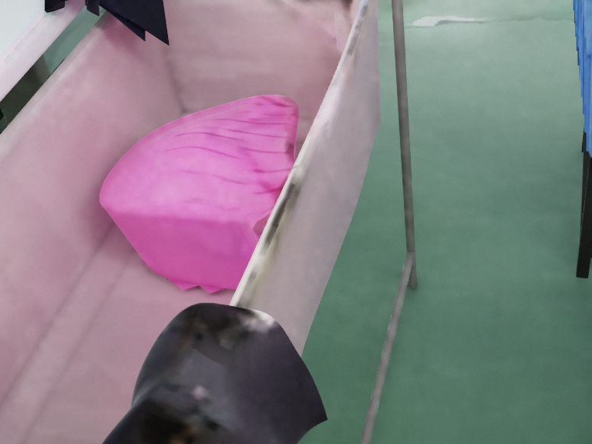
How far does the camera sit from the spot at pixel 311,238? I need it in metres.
1.06 meters
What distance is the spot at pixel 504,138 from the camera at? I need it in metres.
2.11 meters
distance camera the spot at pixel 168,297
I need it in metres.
1.28 meters
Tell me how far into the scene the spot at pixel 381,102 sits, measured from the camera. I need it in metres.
2.29 meters
